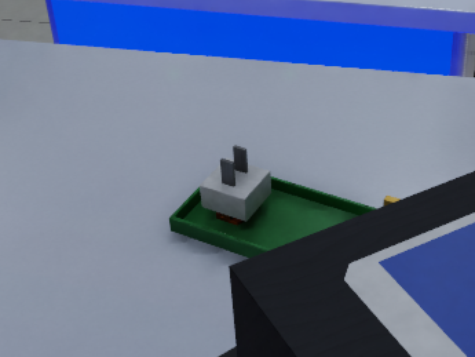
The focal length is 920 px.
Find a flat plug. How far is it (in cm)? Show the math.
Position in the image: (233, 184)
Edges: (215, 210), (254, 166)
Apparent size = √((254 - 215)² + (210 - 166)²) = 59 px
True size ≈ 2.9 cm
Depth = focal length × true size / apparent size = 920 × 2.9 / 59 = 45.2 cm
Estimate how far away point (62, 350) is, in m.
0.395
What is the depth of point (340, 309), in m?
0.205
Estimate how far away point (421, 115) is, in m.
0.529
